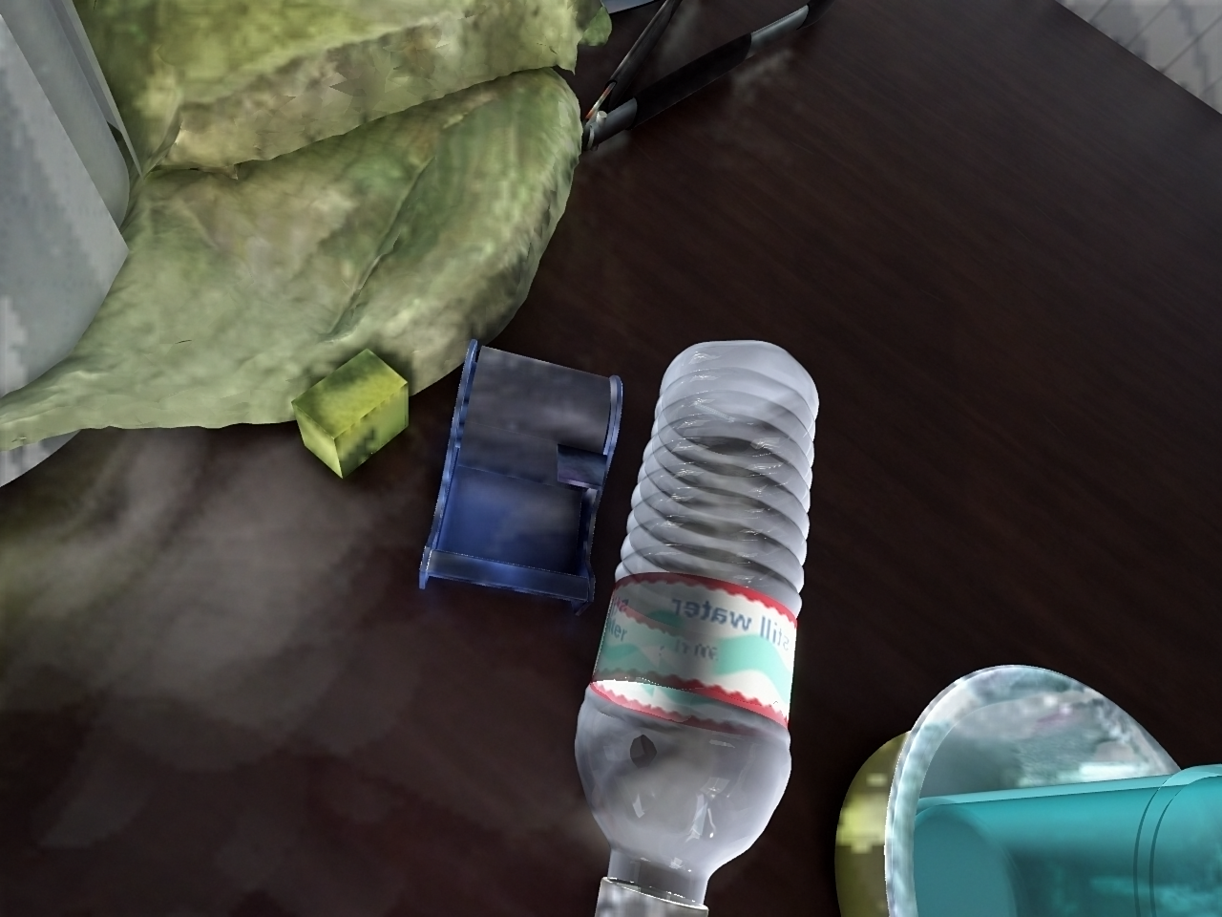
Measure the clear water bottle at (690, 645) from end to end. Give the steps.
True size ≈ 17.3 cm
Edges: (671, 901), (714, 341)
Apparent size = √((714 - 671)² + (901 - 341)²) = 562 px
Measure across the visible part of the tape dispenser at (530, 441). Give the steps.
True size ≈ 8.0 cm
Edges: (505, 589), (544, 361)
Apparent size = √((544 - 505)² + (589 - 361)²) = 231 px
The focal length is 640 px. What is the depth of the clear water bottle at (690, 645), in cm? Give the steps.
Distance from the camera = focal length × true size / apparent size = 640 × 17.3 / 562 = 19.7 cm
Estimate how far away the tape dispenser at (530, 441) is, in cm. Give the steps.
Distance from the camera = focal length × true size / apparent size = 640 × 8.0 / 231 = 22.2 cm
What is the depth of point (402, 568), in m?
0.225
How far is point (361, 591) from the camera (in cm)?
21.8
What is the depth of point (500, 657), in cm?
22.1
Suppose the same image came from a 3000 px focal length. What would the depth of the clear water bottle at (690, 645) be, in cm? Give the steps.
Distance from the camera = focal length × true size / apparent size = 3000 × 17.3 / 562 = 92.3 cm
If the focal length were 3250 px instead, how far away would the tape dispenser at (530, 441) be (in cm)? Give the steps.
Distance from the camera = focal length × true size / apparent size = 3250 × 8.0 / 231 = 112.6 cm
